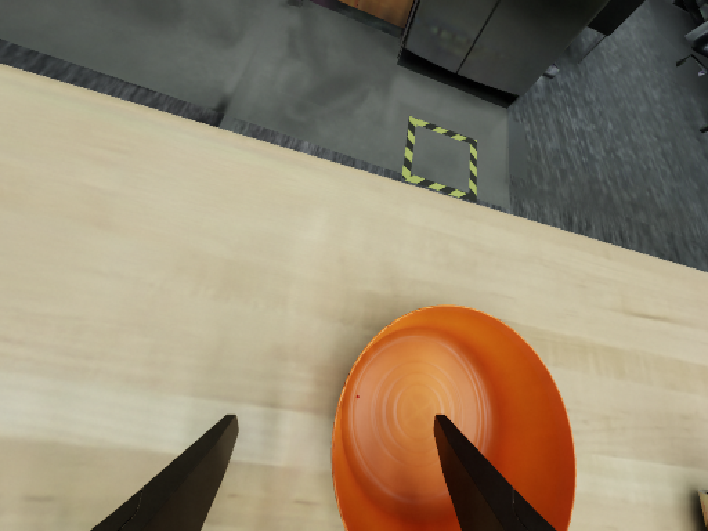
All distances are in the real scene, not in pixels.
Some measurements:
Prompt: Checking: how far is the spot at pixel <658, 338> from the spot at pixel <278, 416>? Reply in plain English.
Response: The direct distance between the spot at pixel <658, 338> and the spot at pixel <278, 416> works out to 31.3 centimetres.

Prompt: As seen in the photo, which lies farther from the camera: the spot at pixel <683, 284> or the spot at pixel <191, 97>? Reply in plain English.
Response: Depth comparison of the spot at pixel <683, 284> and the spot at pixel <191, 97>: the farther is the spot at pixel <191, 97>.

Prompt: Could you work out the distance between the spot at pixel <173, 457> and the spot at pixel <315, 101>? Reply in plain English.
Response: The straight-line distance between the spot at pixel <173, 457> and the spot at pixel <315, 101> is 169.9 centimetres.

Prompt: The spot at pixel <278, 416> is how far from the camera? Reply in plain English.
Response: The camera is separated from the spot at pixel <278, 416> by 13.8 centimetres.

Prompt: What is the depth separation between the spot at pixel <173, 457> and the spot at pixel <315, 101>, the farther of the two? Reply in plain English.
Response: Relative to the spot at pixel <173, 457>, the spot at pixel <315, 101> is further back by 132.6 centimetres.

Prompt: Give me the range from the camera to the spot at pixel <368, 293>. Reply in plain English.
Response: Seen from the camera, the spot at pixel <368, 293> lies at a depth of 16.9 centimetres.

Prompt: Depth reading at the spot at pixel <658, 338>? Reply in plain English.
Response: The distance from the camera to the spot at pixel <658, 338> is 21.2 centimetres.

